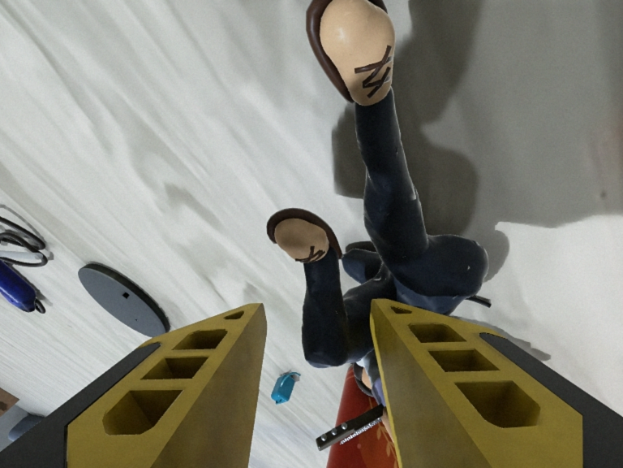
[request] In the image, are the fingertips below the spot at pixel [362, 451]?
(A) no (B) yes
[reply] A
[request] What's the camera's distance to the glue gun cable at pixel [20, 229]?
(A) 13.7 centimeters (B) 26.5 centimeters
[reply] B
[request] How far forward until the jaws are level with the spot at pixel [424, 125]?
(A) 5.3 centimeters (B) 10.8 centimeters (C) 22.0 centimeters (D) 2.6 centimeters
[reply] A
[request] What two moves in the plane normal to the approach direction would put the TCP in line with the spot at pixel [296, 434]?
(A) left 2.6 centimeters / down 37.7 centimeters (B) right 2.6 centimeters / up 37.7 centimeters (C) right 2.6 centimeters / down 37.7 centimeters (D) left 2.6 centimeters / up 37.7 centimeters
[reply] A
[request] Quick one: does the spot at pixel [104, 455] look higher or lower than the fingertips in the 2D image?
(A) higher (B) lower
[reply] B
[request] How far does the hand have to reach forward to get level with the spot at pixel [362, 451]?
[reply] 0.8 centimeters.
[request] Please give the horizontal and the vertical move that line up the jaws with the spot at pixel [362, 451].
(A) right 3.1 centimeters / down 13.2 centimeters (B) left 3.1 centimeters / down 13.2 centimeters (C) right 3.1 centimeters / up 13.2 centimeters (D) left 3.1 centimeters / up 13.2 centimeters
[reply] A
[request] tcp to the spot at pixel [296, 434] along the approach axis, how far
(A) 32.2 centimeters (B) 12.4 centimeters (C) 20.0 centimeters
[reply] B
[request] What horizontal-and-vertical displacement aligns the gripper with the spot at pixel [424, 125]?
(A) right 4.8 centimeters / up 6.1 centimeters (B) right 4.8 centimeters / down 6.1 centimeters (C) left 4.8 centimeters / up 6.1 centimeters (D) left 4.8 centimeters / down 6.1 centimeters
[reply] A
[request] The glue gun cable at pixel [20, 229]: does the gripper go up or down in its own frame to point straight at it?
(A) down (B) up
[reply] A
